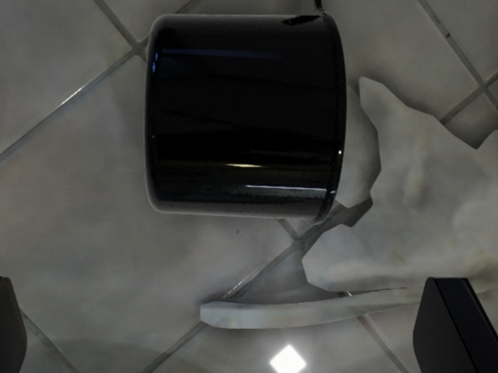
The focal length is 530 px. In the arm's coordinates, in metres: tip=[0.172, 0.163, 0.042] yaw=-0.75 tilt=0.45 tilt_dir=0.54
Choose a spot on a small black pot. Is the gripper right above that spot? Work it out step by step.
Small black pot: pixel (208, 139)
Going straight down, the gripper lands at: (203, 213)
Error right in the picture ≈ 0.000 m
Error up in the picture ≈ 0.028 m
Picture right, in the arm's axes = (cos(yaw), sin(yaw)) = (cos(-0.75), sin(-0.75)) = (0.732, -0.682)
Picture up, in the arm's axes = (-sin(yaw), cos(yaw)) = (0.682, 0.732)
Move = error right · picture right + error up · picture up = 0.000 · (0.732, -0.682) + 0.028 · (0.682, 0.732) = (0.019, 0.020) m
Target = tip + move = (0.172, 0.163) + (0.019, 0.020) = (0.191, 0.183) m
Distance to move = √(0.019² + 0.020²) = 0.028 m
Lined up (within 0.02 m)? 0.028 ≥ 0.02, so no
